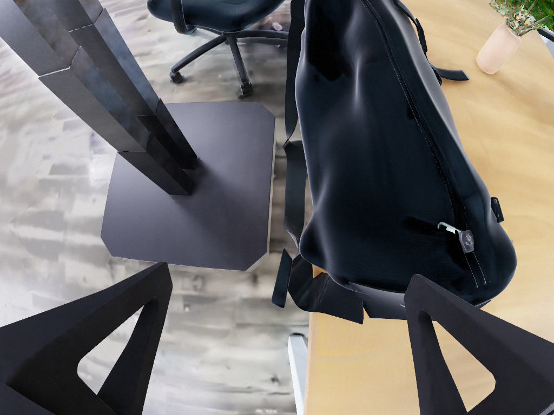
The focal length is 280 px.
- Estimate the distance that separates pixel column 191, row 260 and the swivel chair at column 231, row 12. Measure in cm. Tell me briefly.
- Estimated: 90.9 cm.
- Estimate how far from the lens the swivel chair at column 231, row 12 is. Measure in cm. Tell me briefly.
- Looks like 86.6 cm.
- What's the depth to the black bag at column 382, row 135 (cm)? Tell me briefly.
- Looks like 23.2 cm.
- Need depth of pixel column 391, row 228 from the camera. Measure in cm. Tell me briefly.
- Somewhere near 20.9 cm.
